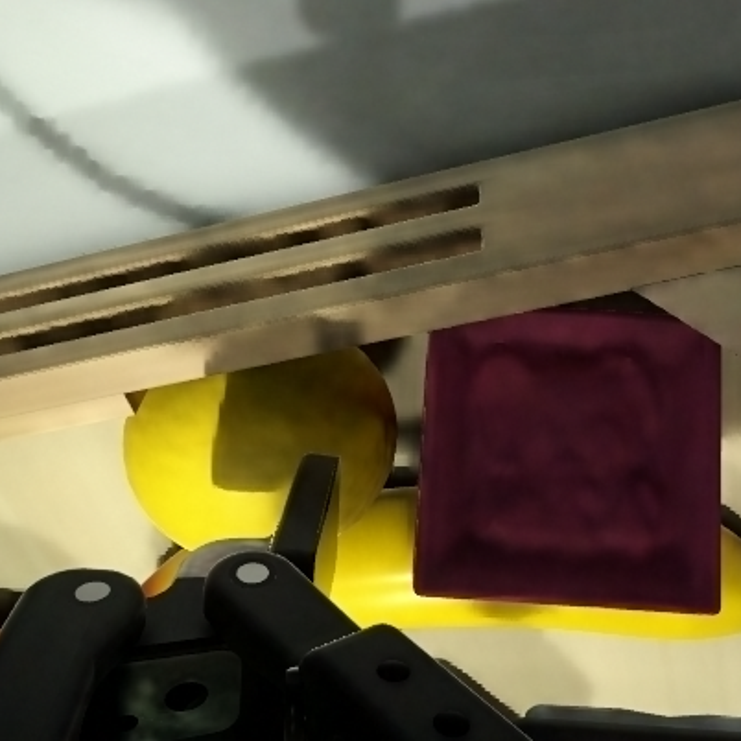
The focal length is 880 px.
Q1. Tool tip moves 8 centimeters along its heading. Still short of the spot at pixel [725, 564] afterwards? Reply YES or NO.
A1. NO

Q2. Compute the distance from the fingertips to the spot at pixel [347, 515]. Use centimetres. Number only.
A2. 4.4

Q3. is it lined up with the spot at pixel [725, 564] within 3 centimeters or not
Reply YES or NO.
A3. NO

